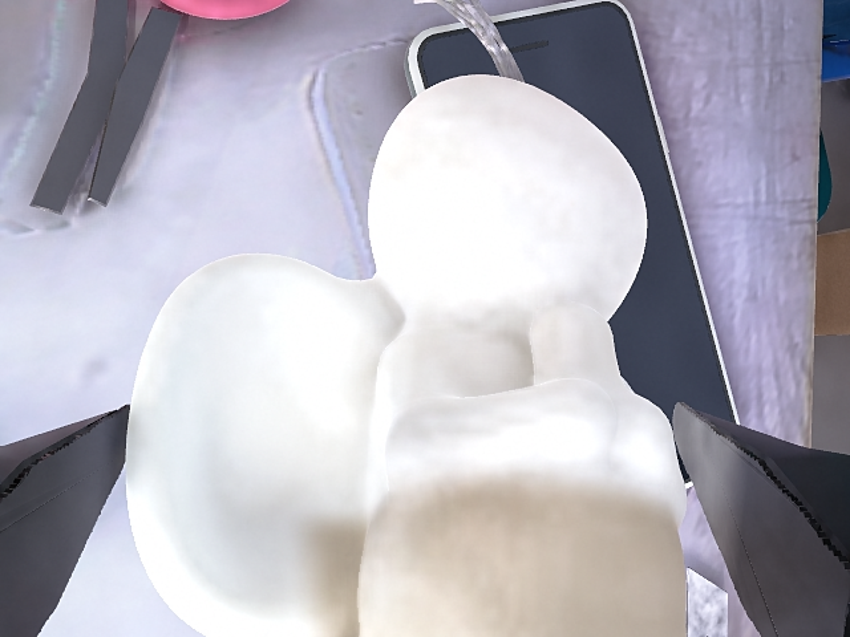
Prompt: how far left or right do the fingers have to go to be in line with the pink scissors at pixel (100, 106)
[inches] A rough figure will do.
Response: 3 inches left

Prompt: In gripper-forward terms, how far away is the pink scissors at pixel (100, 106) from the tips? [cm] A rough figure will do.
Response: approx. 12 centimeters

